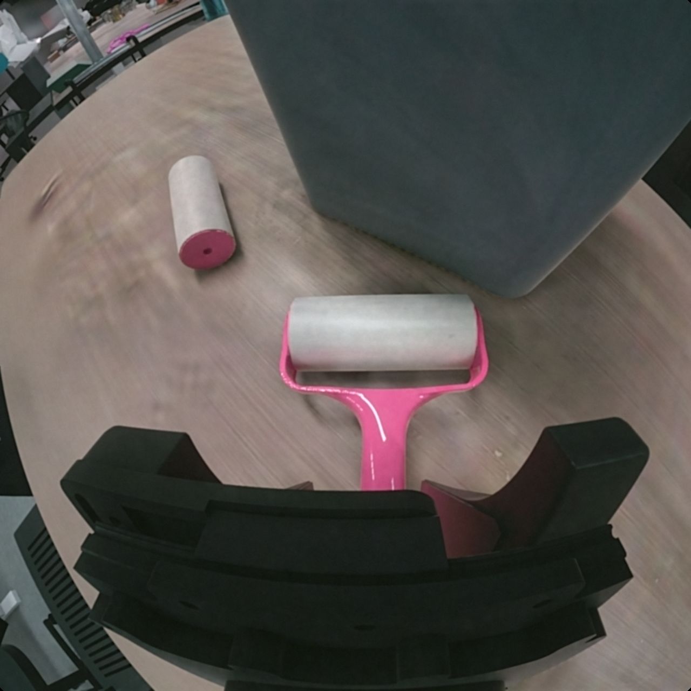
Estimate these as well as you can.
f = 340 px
the white lint roller refill at (197, 212) depth value = 8.2 inches
estimated depth of point (178, 286) = 9.5 inches
camera range to the pink lint roller handle at (389, 406) = 6.1 inches
point (387, 127) observed depth = 5.1 inches
depth at point (652, 161) = 2.9 inches
nearest pick (point (215, 225), point (72, 205)) = point (215, 225)
